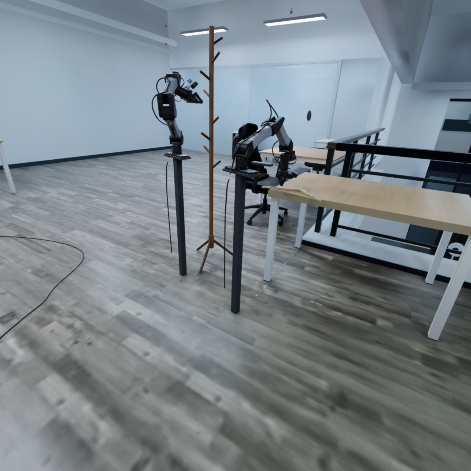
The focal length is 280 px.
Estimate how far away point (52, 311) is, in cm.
180.9
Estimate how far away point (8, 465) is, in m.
1.034
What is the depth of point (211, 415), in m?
1.231
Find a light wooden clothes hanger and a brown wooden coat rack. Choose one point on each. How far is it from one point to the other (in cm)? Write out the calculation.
Light wooden clothes hanger: at (319, 200), depth ≈ 168.4 cm
Brown wooden coat rack: at (211, 237), depth ≈ 238.8 cm
Gap across the image ≈ 76.1 cm
Depth gap = 238.8 - 168.4 = 70.4 cm
Total distance = sqrt(gap across the image^2 + depth gap^2) = sqrt(76.1^2 + 70.4^2) = 103.7 cm
